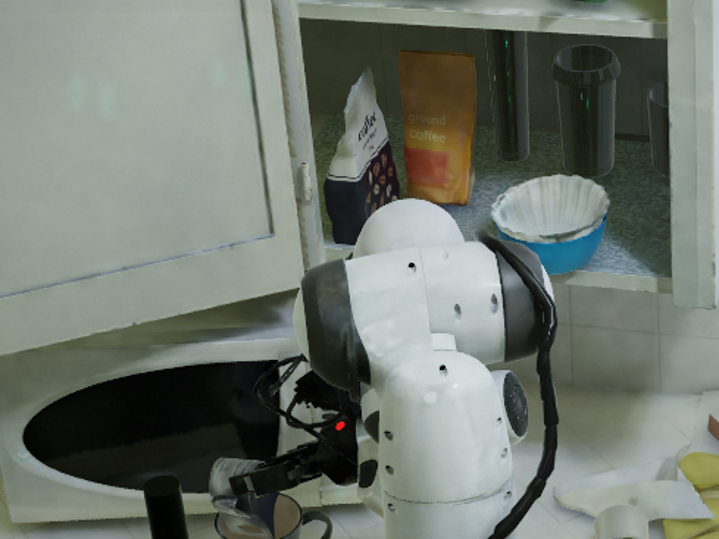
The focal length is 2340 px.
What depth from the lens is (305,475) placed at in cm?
248.4

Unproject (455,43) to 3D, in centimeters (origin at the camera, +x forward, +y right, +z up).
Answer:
(276.2, 11.3, 26.7)

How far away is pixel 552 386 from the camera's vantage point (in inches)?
75.22

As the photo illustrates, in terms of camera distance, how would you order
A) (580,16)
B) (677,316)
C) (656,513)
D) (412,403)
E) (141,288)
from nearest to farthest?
(412,403)
(580,16)
(141,288)
(656,513)
(677,316)

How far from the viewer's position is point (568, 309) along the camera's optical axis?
2.909m

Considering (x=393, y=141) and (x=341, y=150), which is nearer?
(x=341, y=150)

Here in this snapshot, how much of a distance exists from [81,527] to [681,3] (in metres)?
1.001

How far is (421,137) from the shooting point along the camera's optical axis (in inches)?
102.92

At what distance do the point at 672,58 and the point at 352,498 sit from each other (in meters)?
0.716

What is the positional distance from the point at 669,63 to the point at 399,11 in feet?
0.942

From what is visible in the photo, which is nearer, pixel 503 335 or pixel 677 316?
pixel 503 335

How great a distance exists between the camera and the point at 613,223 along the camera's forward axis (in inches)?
101.81

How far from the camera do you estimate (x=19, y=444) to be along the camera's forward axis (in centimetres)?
270.8

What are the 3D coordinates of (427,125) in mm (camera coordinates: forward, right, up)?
(2603, 75, 160)

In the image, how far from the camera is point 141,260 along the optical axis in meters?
2.509

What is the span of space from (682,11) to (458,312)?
516mm

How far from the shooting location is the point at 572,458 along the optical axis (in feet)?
9.289
